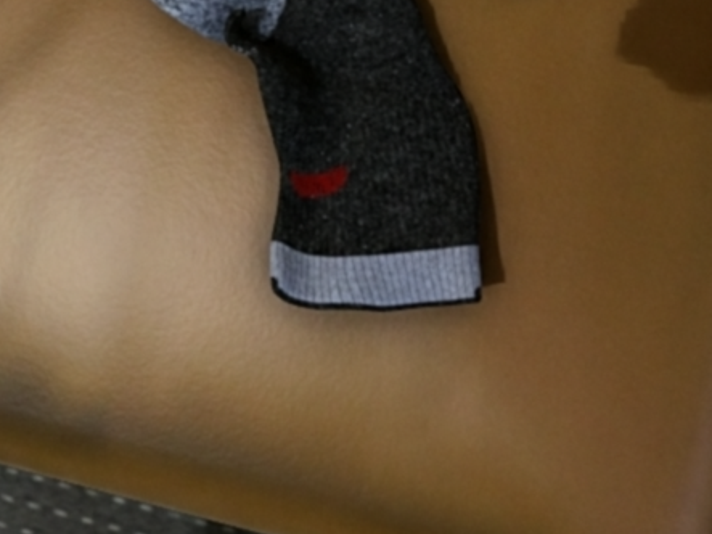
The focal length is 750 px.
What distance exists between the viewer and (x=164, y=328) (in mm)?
275

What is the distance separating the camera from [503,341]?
26.3cm

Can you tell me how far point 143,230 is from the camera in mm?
269

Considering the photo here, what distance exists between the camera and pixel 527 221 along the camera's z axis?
0.836 ft

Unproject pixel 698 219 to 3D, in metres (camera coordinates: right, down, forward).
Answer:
(0.119, -0.017, 0.253)

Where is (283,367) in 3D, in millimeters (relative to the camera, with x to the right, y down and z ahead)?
(-24, 33, 272)

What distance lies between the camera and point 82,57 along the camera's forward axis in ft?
0.86

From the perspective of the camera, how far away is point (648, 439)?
0.27 m

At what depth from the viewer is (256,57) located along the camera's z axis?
0.23 metres

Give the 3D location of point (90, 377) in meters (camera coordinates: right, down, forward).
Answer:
(-0.094, 0.036, 0.284)

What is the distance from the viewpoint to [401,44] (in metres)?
0.24

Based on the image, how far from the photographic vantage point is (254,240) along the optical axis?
0.868 feet
